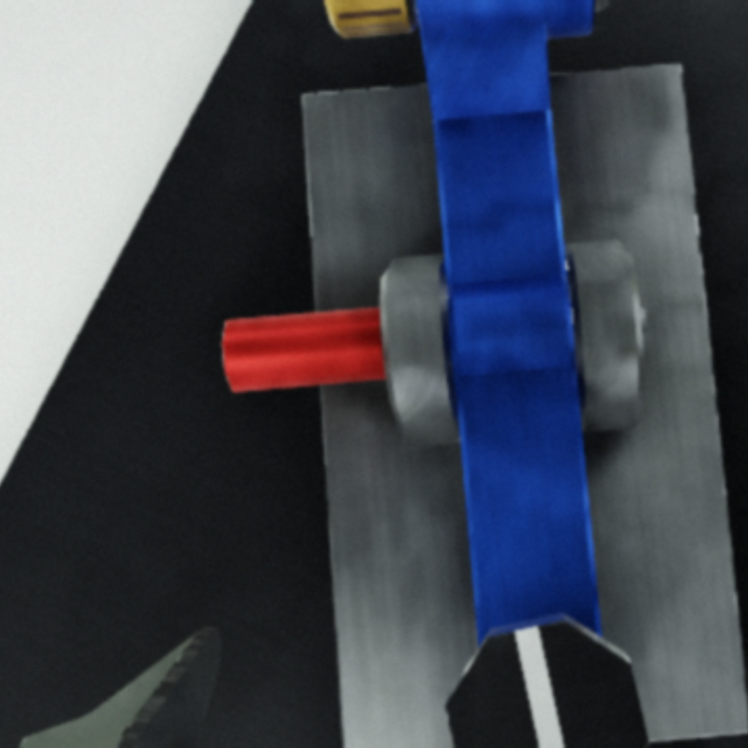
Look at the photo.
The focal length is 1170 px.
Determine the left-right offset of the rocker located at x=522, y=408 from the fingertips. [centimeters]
My estimate is 0.3 centimeters right.
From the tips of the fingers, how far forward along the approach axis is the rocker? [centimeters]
Approx. 1.2 centimeters.
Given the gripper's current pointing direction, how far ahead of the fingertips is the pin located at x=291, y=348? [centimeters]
1.8 centimeters forward.
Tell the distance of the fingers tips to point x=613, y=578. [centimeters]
2.3 centimeters, roughly.
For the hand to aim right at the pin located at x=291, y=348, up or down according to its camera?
Needs to go up.
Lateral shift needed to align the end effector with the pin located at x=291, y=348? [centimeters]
Maybe 3.2 centimeters left.
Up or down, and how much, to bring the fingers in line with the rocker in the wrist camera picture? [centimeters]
Around 2.8 centimeters up, I think.
